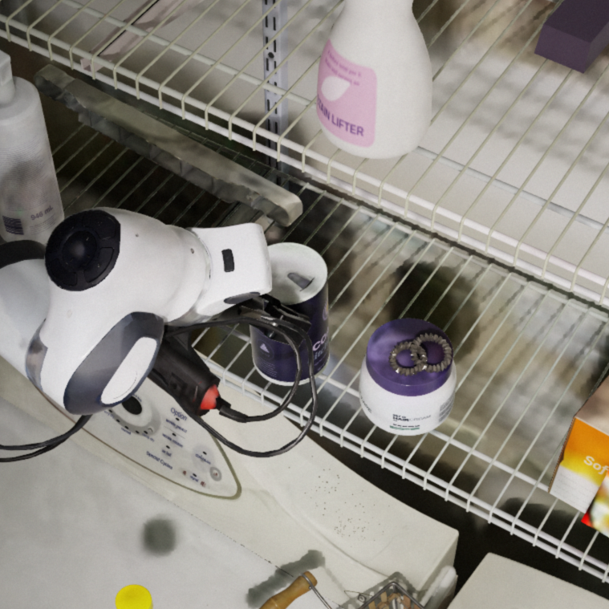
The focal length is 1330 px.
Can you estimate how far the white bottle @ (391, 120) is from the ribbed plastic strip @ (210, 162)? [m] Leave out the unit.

0.57

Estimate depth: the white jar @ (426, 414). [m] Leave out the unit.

1.36

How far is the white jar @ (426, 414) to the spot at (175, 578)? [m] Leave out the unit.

0.45

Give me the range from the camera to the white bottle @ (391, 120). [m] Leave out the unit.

1.08

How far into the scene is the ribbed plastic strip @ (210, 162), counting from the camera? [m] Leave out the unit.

1.62

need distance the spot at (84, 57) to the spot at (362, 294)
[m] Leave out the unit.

0.67

